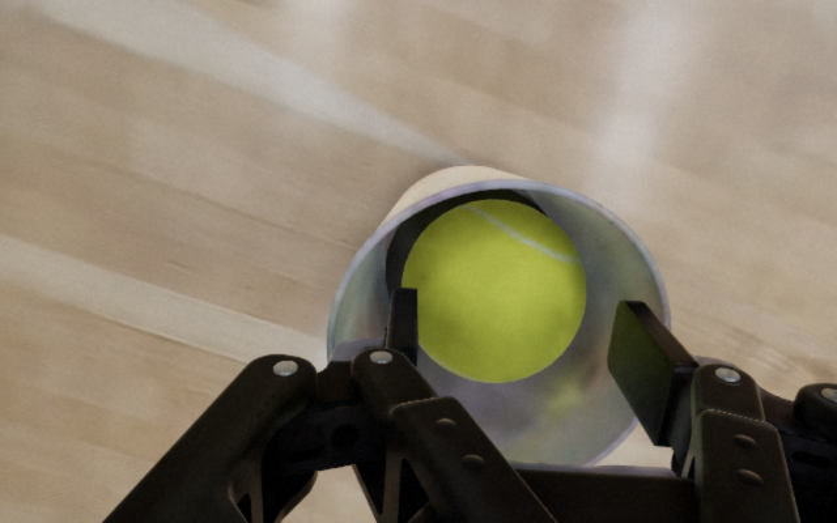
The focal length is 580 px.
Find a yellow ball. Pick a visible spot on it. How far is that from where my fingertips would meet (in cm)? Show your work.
Where the fingertips would meet: pixel (512, 318), depth ~ 16.8 cm
Yellow ball: pixel (502, 330), depth ~ 17.4 cm
Ahead = object depth - fingertip depth = 17.4 - 16.8 = 0.6 cm
Right of the fingertips ~ -0.2 cm
Down from the fingertips ~ 0.4 cm
Total distance = sqrt(ahead**2 + right**2 + down**2) = sqrt(0.6**2 + (-0.2)**2 + 0.4**2) = 0.7 cm
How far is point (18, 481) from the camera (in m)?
0.327
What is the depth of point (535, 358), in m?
0.182
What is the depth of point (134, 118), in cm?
26.3
